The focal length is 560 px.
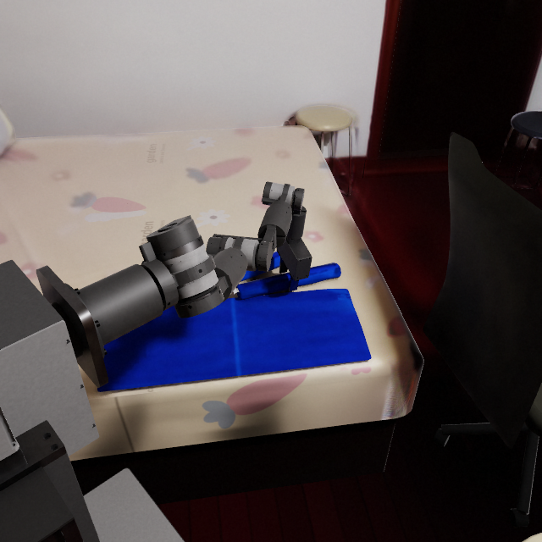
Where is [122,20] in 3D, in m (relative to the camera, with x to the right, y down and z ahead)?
(-0.704, -1.185, 2.635)

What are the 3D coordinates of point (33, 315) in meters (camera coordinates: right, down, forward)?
(-0.306, 0.057, 0.717)

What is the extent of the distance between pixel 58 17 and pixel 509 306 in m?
2.40

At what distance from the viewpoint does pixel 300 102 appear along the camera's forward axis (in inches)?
118.96

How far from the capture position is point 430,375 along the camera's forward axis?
6.963 ft

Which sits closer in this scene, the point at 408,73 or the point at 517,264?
the point at 517,264

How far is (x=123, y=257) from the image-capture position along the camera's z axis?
176.2 centimetres

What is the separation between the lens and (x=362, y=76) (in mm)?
2987

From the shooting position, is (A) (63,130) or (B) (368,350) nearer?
(B) (368,350)

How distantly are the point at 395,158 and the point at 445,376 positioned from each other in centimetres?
158.6

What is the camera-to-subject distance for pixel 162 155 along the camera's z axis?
2.35 m

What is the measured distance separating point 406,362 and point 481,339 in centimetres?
19.9

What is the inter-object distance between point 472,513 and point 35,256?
5.166 feet

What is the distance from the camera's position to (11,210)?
1.98 meters

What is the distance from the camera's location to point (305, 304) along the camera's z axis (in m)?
1.60

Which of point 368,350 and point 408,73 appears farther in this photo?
point 408,73

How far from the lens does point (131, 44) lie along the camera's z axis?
270.6 centimetres
